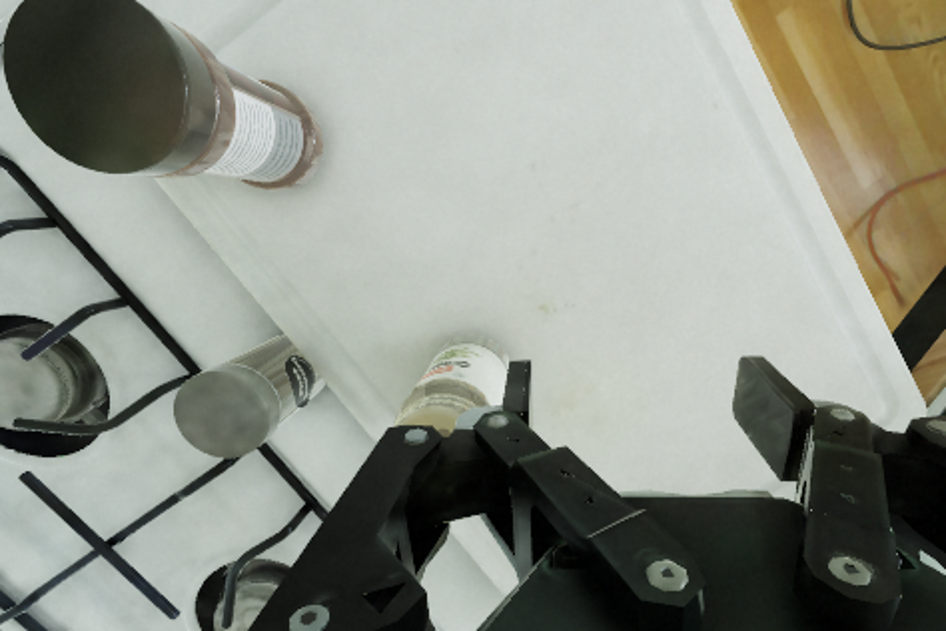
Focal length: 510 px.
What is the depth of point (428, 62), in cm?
25.2
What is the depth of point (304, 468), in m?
0.348
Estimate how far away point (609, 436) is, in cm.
30.9
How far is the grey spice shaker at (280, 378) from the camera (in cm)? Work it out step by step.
Real span ≈ 4.1 cm
Opposite edges: (254, 347), (304, 407)
Span in pixels = sqrt((304 - 254)^2 + (407 - 347)^2) = 78 px
Distance from the camera = focal length * real span / span in pixels = 510 * 4.1 / 78 = 26.8 cm
